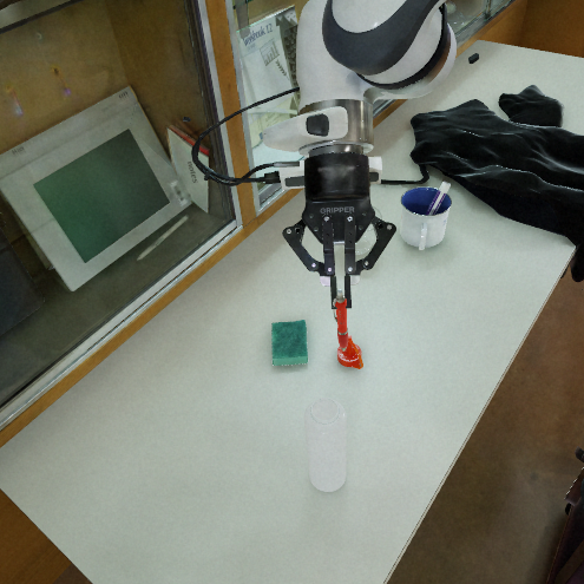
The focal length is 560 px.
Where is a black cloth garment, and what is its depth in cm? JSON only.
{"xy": [579, 203], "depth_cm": 109.3}
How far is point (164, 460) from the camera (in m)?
0.826
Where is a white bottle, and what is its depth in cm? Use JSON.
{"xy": [317, 435], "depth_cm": 67.1}
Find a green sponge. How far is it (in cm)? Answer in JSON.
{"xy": [294, 335], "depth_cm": 95.5}
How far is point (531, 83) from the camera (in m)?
1.606
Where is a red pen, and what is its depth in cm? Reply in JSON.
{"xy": [340, 307], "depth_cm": 63.1}
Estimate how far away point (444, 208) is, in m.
1.122
